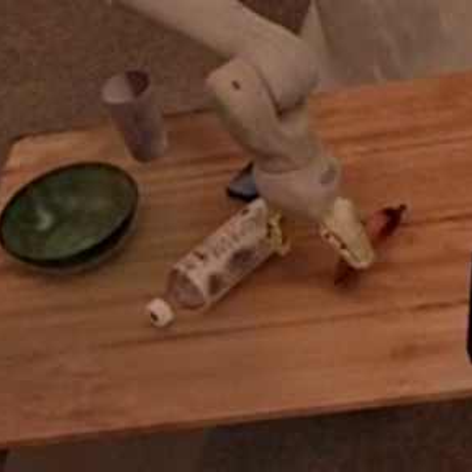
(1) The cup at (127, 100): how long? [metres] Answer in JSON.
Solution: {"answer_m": 0.13}
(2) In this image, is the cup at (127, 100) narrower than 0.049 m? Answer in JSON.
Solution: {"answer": false}
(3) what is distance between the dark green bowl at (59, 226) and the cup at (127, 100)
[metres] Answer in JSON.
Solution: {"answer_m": 0.20}
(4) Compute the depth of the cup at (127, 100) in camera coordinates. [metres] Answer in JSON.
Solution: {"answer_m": 2.90}
